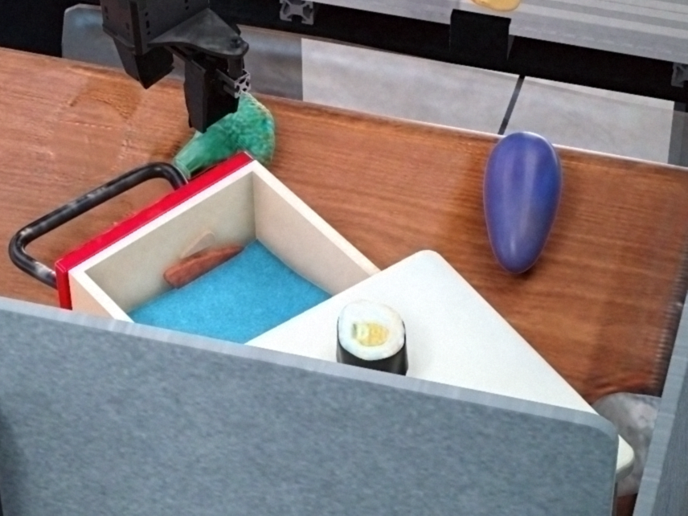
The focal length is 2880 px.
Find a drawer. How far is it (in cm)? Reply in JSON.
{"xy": [127, 267], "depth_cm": 135.1}
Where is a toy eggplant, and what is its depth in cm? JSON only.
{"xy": [512, 221], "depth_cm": 141.3}
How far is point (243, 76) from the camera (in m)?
1.38
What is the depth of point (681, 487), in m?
1.29
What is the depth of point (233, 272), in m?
1.39
